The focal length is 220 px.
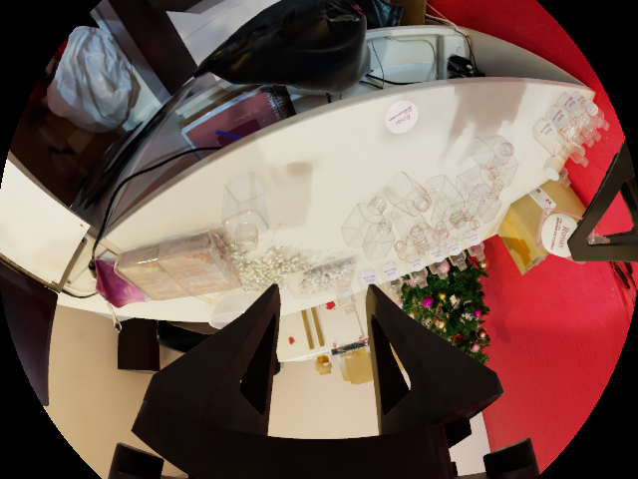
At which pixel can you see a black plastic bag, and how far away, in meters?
[287, 46], 0.205 meters

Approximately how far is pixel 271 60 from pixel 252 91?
0.161m

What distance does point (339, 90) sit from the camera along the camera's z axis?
36.3cm

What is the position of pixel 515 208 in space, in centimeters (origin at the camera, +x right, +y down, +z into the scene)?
(37.6, -6.0, 30.4)

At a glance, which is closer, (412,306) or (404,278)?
(404,278)

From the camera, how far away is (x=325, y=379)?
5.087 feet

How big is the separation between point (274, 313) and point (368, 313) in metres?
0.046

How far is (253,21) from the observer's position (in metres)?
0.193

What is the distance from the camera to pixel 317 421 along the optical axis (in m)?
1.387

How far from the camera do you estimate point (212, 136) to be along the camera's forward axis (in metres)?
0.402

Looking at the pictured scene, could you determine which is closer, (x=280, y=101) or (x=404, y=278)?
(x=280, y=101)

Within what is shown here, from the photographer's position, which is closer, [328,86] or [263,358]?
[263,358]

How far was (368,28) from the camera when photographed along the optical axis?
405mm

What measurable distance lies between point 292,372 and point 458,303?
1536mm

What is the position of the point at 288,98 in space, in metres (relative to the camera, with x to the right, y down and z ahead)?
(-0.064, -0.296, 0.399)

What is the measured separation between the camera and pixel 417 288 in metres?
0.719

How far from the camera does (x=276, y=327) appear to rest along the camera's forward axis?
3.92 inches

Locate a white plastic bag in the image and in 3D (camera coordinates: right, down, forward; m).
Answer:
(116, 90), at (-0.375, -0.276, 0.219)
